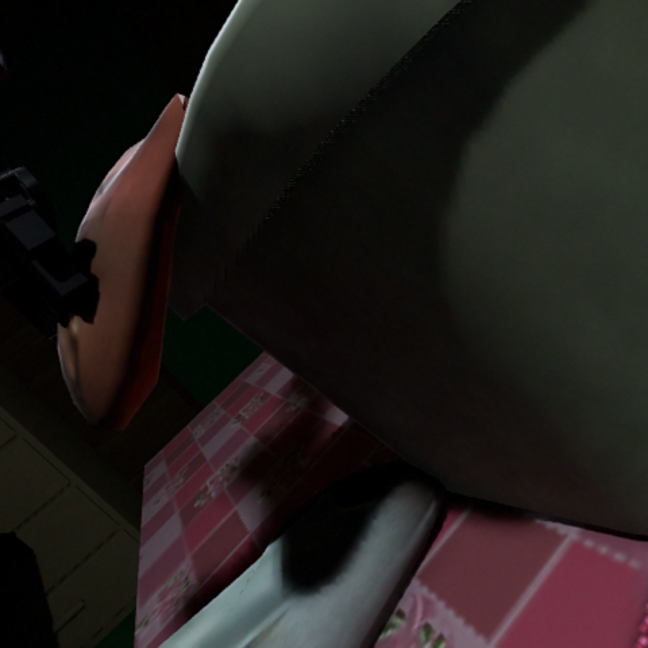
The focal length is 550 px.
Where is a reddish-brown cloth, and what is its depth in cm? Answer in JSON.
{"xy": [132, 272], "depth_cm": 19.8}
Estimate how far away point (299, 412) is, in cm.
77.0
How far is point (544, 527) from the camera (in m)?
0.324
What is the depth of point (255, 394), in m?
1.009
